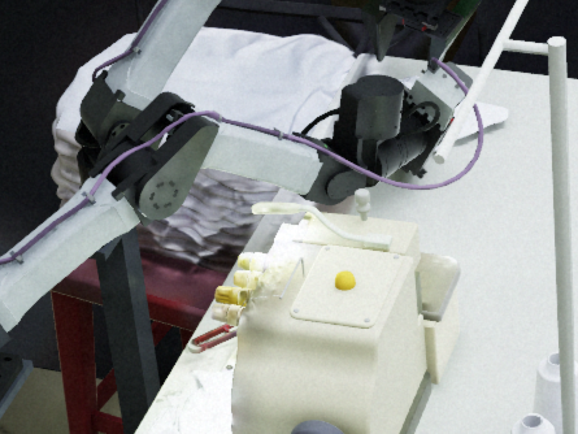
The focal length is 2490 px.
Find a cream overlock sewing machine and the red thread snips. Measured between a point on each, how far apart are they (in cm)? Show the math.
Cream overlock sewing machine: pixel (289, 352), depth: about 257.4 cm
Red thread snips: pixel (199, 347), depth: about 284.5 cm
Gap in the image plane: about 9.6 cm
Depth gap = 284.5 - 257.4 = 27.1 cm
Straight-line distance = sqrt(gap in the image plane^2 + depth gap^2) = sqrt(9.6^2 + 27.1^2) = 28.8 cm
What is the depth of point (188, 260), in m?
3.416
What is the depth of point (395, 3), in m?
3.150
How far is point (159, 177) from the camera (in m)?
2.746
